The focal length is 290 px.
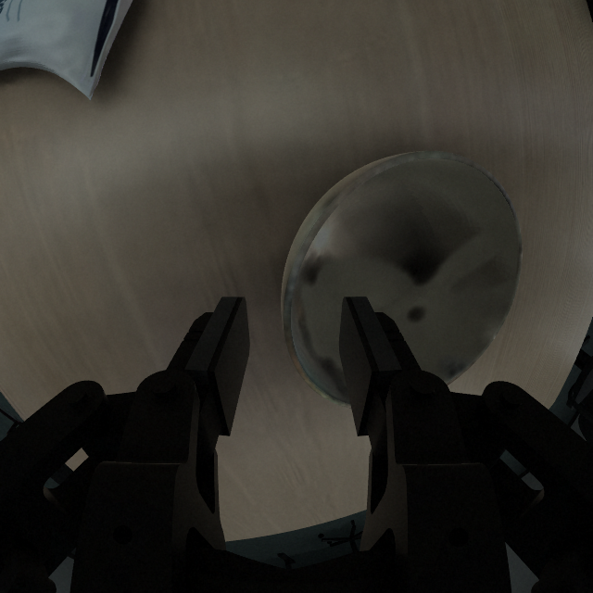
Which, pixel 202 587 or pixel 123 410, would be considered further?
pixel 123 410

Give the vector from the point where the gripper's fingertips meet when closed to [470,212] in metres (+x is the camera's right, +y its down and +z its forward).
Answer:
(0.086, -0.052, 0.033)

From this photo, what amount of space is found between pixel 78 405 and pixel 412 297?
6.52 inches

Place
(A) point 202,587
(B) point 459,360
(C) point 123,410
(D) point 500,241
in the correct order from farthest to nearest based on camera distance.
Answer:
1. (B) point 459,360
2. (D) point 500,241
3. (C) point 123,410
4. (A) point 202,587

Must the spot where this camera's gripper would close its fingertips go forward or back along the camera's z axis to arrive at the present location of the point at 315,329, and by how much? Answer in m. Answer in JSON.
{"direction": "forward", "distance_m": 0.054}

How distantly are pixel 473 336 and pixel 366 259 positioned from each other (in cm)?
7.4

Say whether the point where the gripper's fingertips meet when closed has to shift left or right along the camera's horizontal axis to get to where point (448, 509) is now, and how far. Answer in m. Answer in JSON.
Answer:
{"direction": "right", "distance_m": 0.018}

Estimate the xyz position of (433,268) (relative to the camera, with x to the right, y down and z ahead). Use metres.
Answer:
(0.079, -0.016, 0.155)

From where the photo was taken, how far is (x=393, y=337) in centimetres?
7.3

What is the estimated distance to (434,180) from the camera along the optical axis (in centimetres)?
11.4

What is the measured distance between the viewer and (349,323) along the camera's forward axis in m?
0.079

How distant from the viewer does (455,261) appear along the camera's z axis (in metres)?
0.146

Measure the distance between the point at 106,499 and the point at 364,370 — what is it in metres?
0.054

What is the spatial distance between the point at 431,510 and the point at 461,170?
0.113 meters

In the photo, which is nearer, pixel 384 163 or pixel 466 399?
pixel 466 399

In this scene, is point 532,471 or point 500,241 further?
point 500,241

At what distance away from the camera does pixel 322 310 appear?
0.491 feet

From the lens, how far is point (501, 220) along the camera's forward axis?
0.107 metres

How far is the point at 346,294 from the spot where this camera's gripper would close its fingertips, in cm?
7.8

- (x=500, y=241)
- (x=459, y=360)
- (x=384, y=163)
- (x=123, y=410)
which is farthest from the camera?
(x=459, y=360)

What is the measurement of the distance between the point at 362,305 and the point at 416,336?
0.310 feet

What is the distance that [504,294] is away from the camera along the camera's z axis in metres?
0.123

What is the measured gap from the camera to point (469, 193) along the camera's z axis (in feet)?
0.362

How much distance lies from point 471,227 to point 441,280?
3.7 centimetres

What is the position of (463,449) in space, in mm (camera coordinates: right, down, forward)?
(26, 24, 36)

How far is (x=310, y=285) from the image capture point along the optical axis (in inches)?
5.57

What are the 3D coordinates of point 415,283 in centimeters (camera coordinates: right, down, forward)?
(7.0, -0.8, 16.3)
